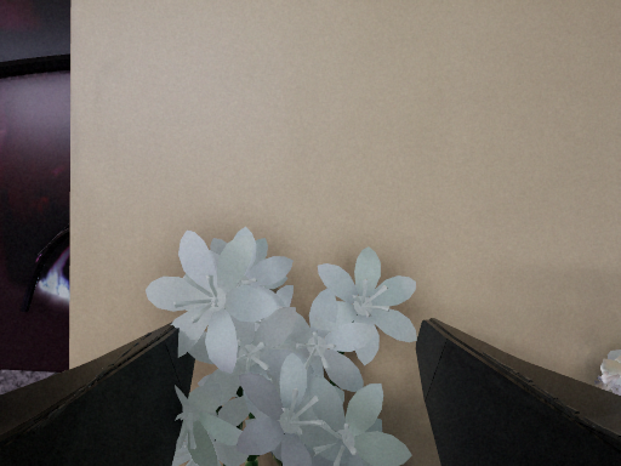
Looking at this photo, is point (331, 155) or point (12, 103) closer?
point (331, 155)

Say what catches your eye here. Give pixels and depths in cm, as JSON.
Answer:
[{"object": "white flower sprigs", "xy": [309, 402], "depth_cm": 9.8}]

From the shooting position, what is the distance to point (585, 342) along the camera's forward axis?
5.50 inches

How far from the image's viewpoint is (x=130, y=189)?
0.452 feet

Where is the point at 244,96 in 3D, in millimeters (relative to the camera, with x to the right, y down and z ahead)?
(-19, -39, 137)

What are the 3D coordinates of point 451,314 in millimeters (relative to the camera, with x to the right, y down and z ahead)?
(41, 24, 139)

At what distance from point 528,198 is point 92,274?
0.421ft

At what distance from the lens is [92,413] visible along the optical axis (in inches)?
2.53

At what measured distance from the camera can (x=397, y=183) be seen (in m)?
0.138

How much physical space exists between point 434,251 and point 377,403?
0.056 meters

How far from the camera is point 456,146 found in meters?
0.138

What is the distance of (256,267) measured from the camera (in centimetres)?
11.9

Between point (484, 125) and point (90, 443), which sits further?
point (484, 125)

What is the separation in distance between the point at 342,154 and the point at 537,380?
3.44 inches

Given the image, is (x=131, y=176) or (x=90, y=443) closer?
(x=90, y=443)

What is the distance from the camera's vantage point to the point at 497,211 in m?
0.139

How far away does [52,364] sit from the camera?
16.97 inches

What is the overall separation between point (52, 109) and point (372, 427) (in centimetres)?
42.4
